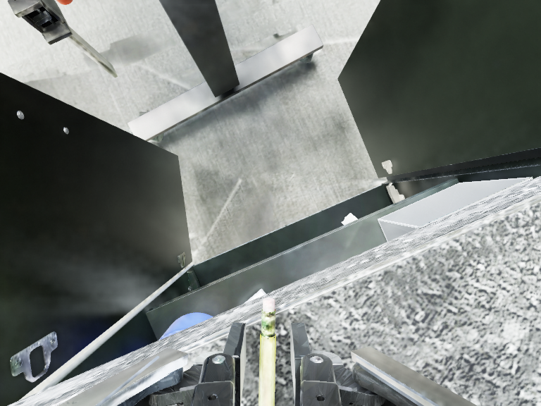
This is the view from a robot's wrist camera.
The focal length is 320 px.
Give an estimate of the distance between the yellow pencil at 267,311 and pixel 145,362. Use m.
I'd say 0.065 m.

What's the z-distance of the yellow pencil at 267,311 from the camera? Use m.
Maybe 0.162 m.

Is it pixel 456,369 or pixel 62,91 that's farther from the camera?
Pixel 62,91 is the more distant one.

Less than 0.07 m between the lens and pixel 85,383?
No.

the depth at pixel 145,362? Use m.
0.112 m.

Between pixel 131,57 and pixel 463,267, which is at greater depth?
It would be pixel 131,57.

I'd like the distance from the camera to pixel 367,103. Use m.
0.786 m or so.

